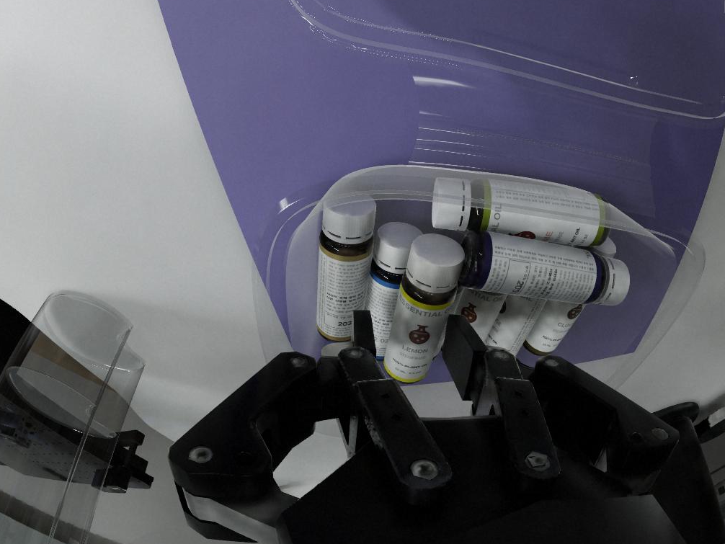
- spatial distance the clear container at pixel (52, 427) to the white bottle at pixel (419, 336): 205 millimetres
- nearer the camera, the surface at (258, 495) or the clear container at pixel (52, 427): The surface at (258, 495)
- direct distance the surface at (166, 411)–the surface at (358, 137): 321 millimetres
- the white bottle at pixel (419, 336) or the surface at (166, 411) farther away: The surface at (166, 411)
- the surface at (527, 477) → the surface at (386, 331) length: 127 millimetres
- the surface at (358, 137) distance from lens: 154 millimetres
